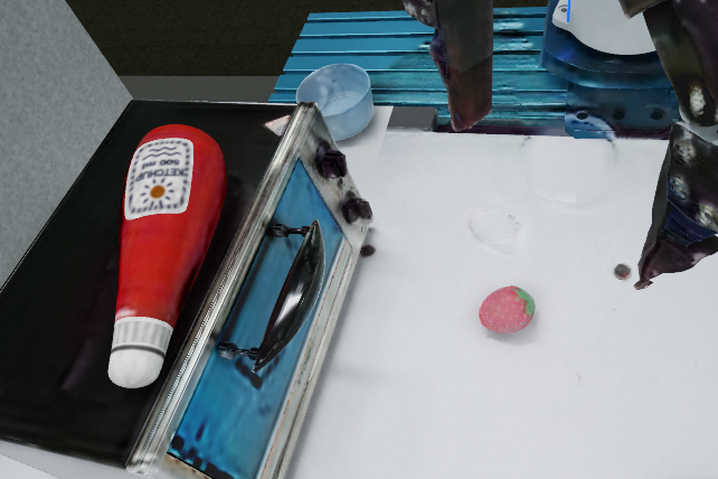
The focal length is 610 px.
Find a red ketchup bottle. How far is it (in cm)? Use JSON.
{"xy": [169, 249], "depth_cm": 47.7}
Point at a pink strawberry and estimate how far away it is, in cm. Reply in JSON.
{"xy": [516, 306], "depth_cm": 63.8}
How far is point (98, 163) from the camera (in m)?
0.629
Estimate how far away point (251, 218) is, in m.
0.548
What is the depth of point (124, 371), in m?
0.441
